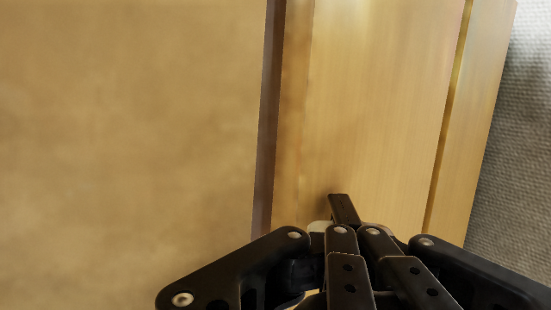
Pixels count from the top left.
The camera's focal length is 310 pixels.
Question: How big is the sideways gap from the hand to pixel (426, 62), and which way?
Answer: Something like 0.076 meters to the right.

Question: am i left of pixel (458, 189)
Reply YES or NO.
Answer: YES

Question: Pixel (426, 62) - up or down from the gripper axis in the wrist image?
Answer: I'd say up.

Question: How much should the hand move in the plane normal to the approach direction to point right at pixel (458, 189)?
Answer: The gripper should go 0.184 meters to the right and 0.070 meters down.

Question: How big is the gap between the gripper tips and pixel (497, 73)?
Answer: About 0.370 meters straight-line.

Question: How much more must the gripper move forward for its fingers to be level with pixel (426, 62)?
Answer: It's 0.088 meters.

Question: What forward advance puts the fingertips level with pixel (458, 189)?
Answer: 0.207 meters in the pointing direction.

